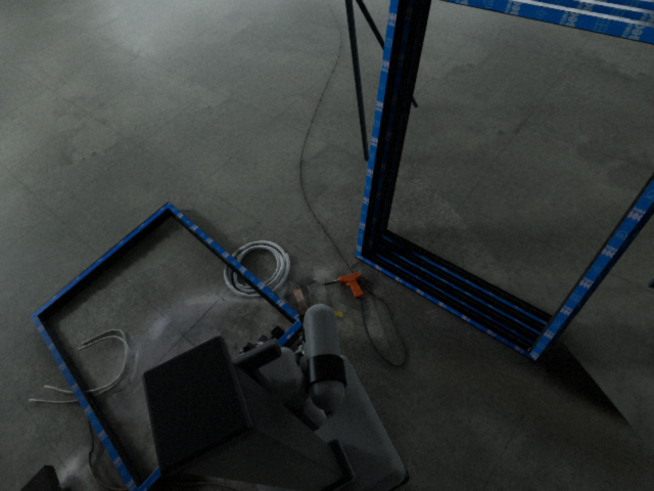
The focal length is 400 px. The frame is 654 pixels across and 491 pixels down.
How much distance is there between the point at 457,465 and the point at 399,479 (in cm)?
27.9

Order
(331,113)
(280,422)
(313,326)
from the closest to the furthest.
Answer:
(280,422) → (313,326) → (331,113)

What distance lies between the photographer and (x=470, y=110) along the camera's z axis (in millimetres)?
2413

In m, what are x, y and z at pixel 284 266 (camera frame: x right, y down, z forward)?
(-0.211, 0.104, 1.991)

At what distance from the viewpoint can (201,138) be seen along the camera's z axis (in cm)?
265.8

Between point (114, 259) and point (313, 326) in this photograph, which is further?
point (114, 259)

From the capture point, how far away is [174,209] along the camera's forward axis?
2247 mm

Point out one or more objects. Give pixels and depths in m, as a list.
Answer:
- white hose coil [281,271]: 1.960 m

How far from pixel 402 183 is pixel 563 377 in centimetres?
117.9

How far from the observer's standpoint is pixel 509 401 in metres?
1.525

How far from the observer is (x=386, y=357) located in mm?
1686

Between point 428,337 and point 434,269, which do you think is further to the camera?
point 434,269

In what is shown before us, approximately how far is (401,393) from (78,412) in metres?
1.410

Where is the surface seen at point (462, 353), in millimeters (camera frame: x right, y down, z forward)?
(559, 445, 1648)

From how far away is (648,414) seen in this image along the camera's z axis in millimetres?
1434

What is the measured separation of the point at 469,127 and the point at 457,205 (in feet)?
1.922

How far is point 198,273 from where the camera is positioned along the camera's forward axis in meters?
2.068

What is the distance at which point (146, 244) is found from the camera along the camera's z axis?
222.7cm
